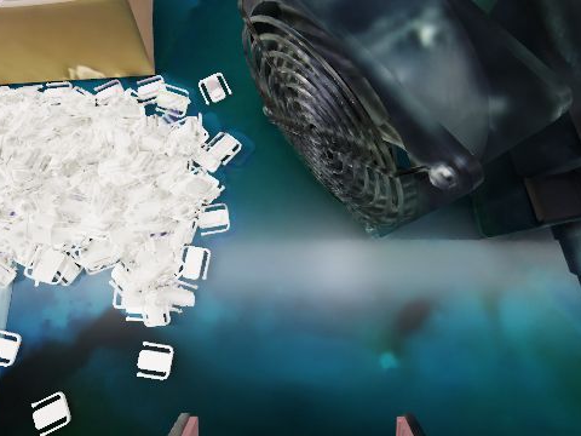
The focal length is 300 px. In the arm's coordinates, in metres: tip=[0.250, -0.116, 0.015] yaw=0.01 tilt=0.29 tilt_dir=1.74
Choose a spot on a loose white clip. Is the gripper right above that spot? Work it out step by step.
Loose white clip: pixel (216, 96)
Where the gripper would land: (299, 378)
Gap right in the image ≈ -0.060 m
Gap up in the image ≈ 0.188 m
Image right, in the arm's axes = (cos(yaw), sin(yaw)) = (cos(0.01), sin(0.01)) = (1.000, 0.010)
Image up, in the arm's axes = (-sin(yaw), cos(yaw)) = (-0.010, 1.000)
Move = gap right × image right + gap up × image up = -0.060 × (1.000, 0.010) + 0.188 × (-0.010, 1.000) = (-0.062, 0.187) m
New position = tip + move = (0.250, -0.116) + (-0.062, 0.187) = (0.188, 0.071) m
Length of the move = √((-0.062)² + 0.187²) = 0.197 m
Lined up (within 0.02 m)? 0.197 ≥ 0.02, so no
